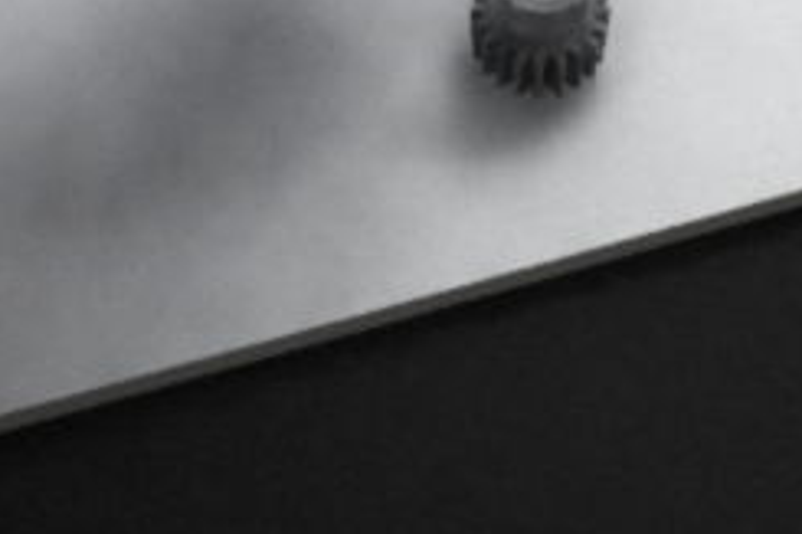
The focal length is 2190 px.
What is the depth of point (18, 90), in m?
0.351
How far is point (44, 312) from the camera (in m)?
0.330
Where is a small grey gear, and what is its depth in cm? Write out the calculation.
Position in the image: (528, 44)
Endpoints: (471, 16), (608, 16)
Apparent size = 608 - 471 = 137 px
Real size: about 2.2 cm
Depth = focal length * real size / apparent size = 2190 * 2.2 / 137 = 35.2 cm
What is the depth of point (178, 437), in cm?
32.8
